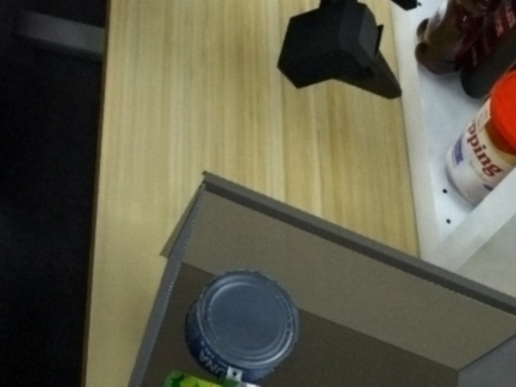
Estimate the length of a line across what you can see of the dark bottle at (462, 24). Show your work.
Actual span ≈ 4.8 cm
Endpoints: (436, 8), (477, 34)
Span in pixels = √((477 - 436)² + (34 - 8)²) = 49 px
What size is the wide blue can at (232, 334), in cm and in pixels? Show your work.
Actual span ≈ 9.2 cm
Endpoints: (200, 367), (281, 285)
Span in pixels = √((281 - 200)² + (367 - 285)²) = 115 px
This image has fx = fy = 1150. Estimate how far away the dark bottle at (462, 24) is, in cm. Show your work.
Distance = focal length · actual span / span in pixels = 1150 · 4.8 / 49 = 112.7 cm
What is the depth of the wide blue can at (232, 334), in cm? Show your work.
Distance = focal length · actual span / span in pixels = 1150 · 9.2 / 115 = 92.0 cm
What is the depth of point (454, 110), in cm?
111.9
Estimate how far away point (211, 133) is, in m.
1.03
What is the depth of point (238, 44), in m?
1.10
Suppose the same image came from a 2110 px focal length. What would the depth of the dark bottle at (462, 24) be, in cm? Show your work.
Distance = focal length · actual span / span in pixels = 2110 · 4.8 / 49 = 206.7 cm
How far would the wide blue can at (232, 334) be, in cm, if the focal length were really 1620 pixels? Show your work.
Distance = focal length · actual span / span in pixels = 1620 · 9.2 / 115 = 129.6 cm
